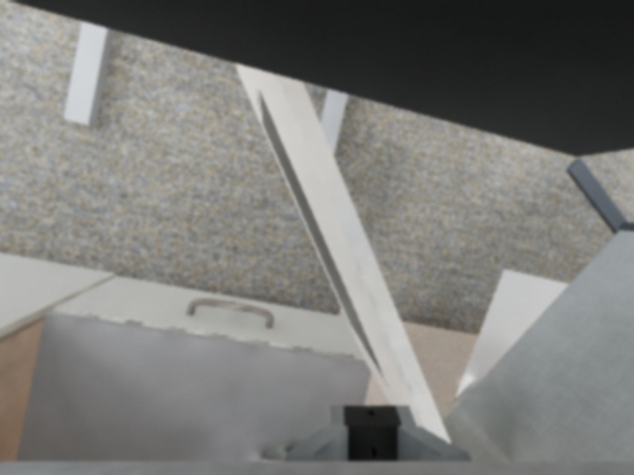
1. Would the oven drawer near (337, 342) be farther from the viewpoint than the oven door near (370, 296)?
yes
2. The point at (593, 197) closer than 30 cm to the lens?
no
3. What's the depth of the point at (565, 380) in this frame? (Unit: cm)
approx. 49.7 cm
4. At what distance from the camera does the point at (471, 248) appear? (Unit: cm)
approx. 60.5 cm
5. How far is it from the oven door near (370, 296) over to the oven drawer near (337, 342)? (Unit: cm)
approx. 29.8 cm
6. How far into the scene is the point at (595, 230), counting from the camera? (Unit: cm)
approx. 63.1 cm
7. Say the depth of the point at (487, 427). (Unit: cm)
approx. 53.8 cm
8. How far do you reckon the point at (61, 258) is from the point at (309, 251)? (Unit: cm)
approx. 33.9 cm
